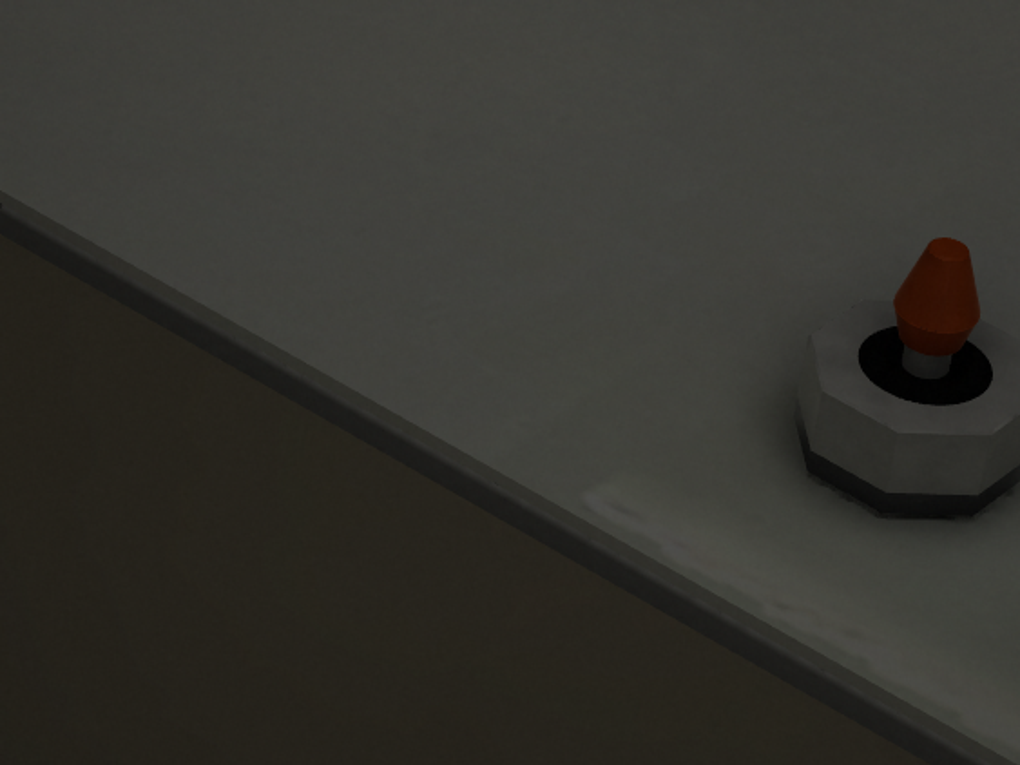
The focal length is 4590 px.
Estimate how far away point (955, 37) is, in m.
0.664
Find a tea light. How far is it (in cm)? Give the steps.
Position in the image: (928, 410)
Opposite edges: (849, 308), (993, 500)
Apparent span = √((993 − 849)² + (500 − 308)²) = 240 px
Actual span ≈ 3.1 cm
Depth = focal length × actual span ÷ apparent span = 4590 × 3.1 ÷ 240 = 59.3 cm
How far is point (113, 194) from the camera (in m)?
0.602
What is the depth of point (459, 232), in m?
0.606
